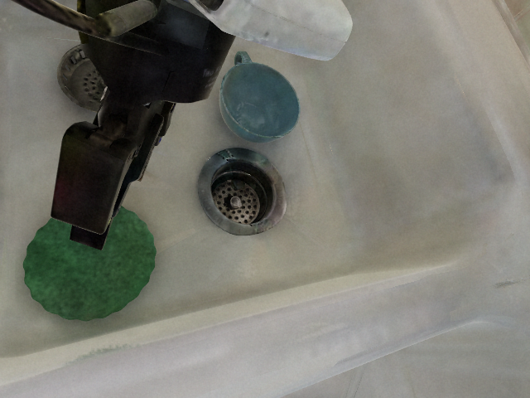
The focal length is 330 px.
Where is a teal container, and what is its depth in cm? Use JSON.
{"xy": [247, 106], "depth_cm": 43.2}
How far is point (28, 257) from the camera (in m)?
0.25
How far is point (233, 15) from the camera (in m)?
0.10
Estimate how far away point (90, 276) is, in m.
0.26
